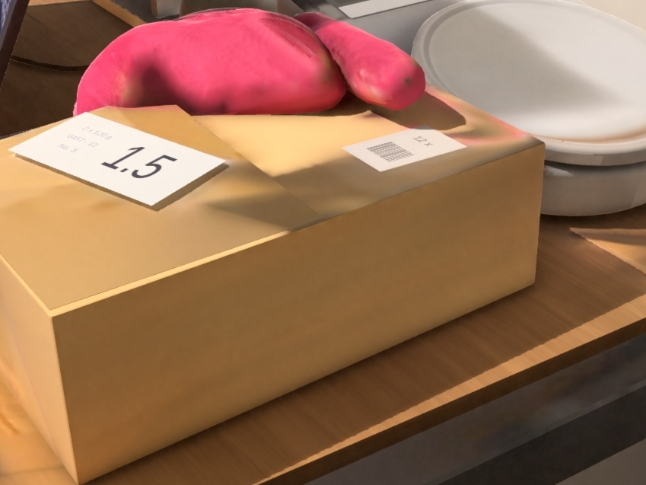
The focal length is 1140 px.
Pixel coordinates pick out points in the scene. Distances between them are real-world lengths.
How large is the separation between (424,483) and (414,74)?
0.166m

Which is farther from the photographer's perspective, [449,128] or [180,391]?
[449,128]

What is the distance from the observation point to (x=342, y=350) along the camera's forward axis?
1.389 feet

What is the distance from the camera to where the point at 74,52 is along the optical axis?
747 mm

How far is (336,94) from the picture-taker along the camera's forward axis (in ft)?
1.549

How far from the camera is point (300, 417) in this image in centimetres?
40.4

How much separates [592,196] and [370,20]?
0.507 ft

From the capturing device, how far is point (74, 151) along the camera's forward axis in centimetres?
43.8

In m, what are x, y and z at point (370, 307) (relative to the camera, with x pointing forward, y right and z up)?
(0.424, 0.018, -0.024)

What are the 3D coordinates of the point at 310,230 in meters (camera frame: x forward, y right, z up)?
(0.391, -0.004, 0.004)

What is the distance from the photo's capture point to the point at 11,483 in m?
0.377

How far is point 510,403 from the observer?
409 millimetres

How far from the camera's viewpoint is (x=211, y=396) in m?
0.393

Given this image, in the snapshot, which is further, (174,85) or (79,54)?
(79,54)

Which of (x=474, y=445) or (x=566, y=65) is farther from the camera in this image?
(x=566, y=65)

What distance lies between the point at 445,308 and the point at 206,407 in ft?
0.358

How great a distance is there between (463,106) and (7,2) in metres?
0.218
